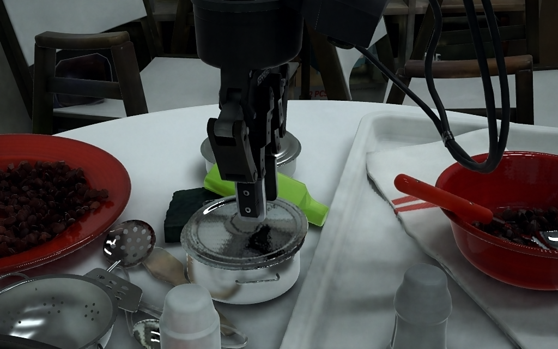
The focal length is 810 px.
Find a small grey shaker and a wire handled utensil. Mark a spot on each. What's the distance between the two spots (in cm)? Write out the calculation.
Small grey shaker: pixel (420, 282), depth ~ 52.8 cm
Wire handled utensil: pixel (126, 303), depth ~ 61.6 cm
Gap in the image plane ~ 20.9 cm
Depth gap = 61.6 - 52.8 = 8.8 cm
Total distance = sqrt(gap in the image plane**2 + depth gap**2) = sqrt(20.9**2 + 8.8**2) = 22.7 cm
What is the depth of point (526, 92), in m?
1.43
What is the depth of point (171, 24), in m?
2.46
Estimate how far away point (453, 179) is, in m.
0.69
